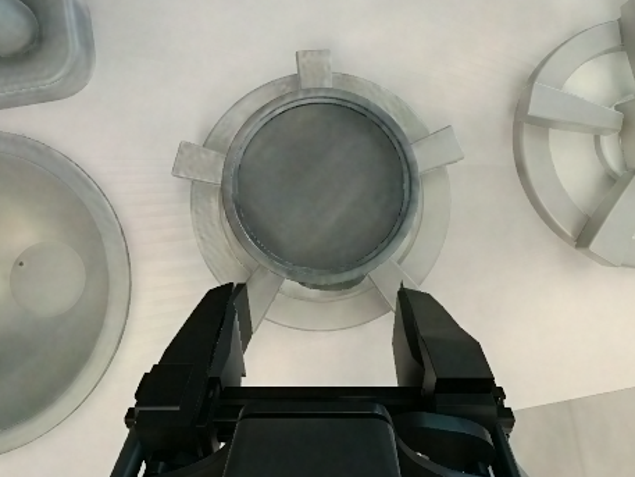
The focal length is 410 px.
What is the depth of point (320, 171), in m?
0.138
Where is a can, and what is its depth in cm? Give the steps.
Pixel: (289, 175)
Edges: (250, 115), (390, 255)
Size in pixels = √((390 - 250)² + (255 - 115)²) = 198 px
True size ≈ 6.5 cm
Distance from the camera = focal length × true size / size in pixels = 410 × 6.5 / 198 = 13.5 cm
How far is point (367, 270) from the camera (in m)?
0.131
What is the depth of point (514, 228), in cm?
21.3
